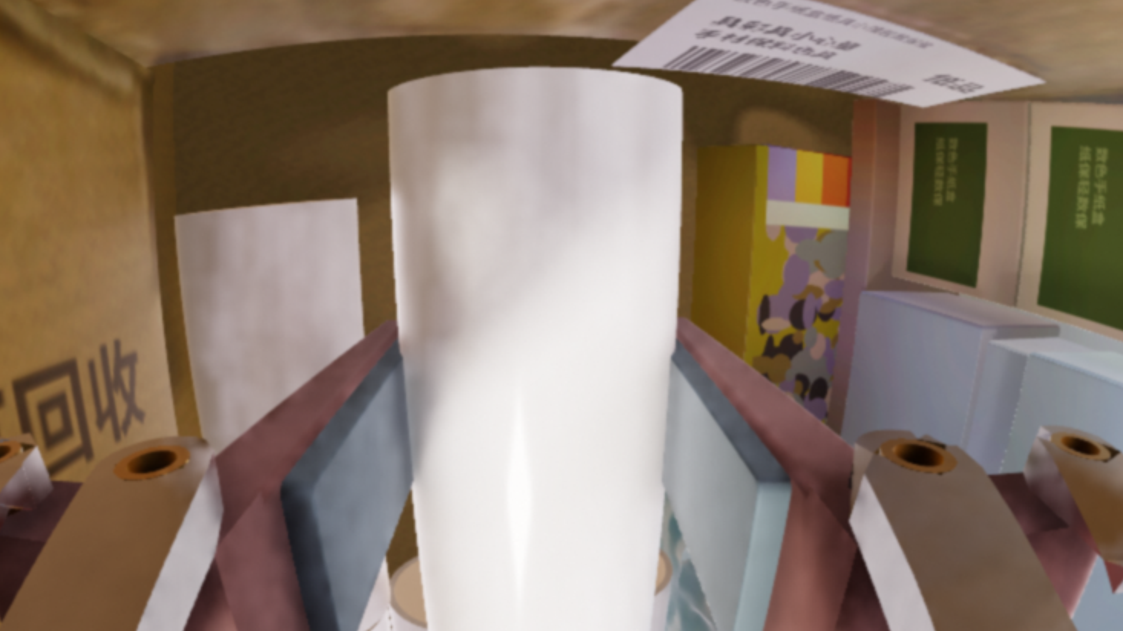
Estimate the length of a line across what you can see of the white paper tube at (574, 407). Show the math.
Physical size ≈ 3.5 cm
Edge pixels: (407, 407), (667, 407)
Apparent size = 667 − 407 = 260 px
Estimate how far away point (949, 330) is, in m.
0.12
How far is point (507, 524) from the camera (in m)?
0.08
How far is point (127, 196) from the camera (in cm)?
7.5
